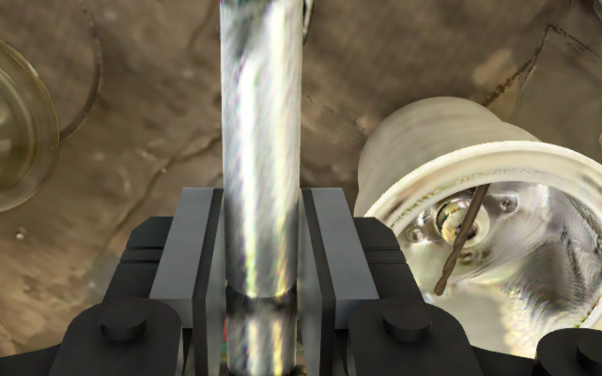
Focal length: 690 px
Is the spot at pixel x=418, y=323 less than 0.1 metres away from where the picture was taken? Answer in JSON.
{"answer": true}
Tell me how far into the scene the spot at pixel x=545, y=276 sits, measured from the camera. Measure in meters. Answer in JSON.
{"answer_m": 0.328}
Between the spot at pixel x=432, y=145 and the spot at pixel x=588, y=269, how far is it? Measure in meters. Answer in JSON.
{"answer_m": 0.086}
How far does the spot at pixel x=403, y=194 sit from the spot at pixel x=418, y=323? Measure in meters. Answer in JSON.
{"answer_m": 0.195}
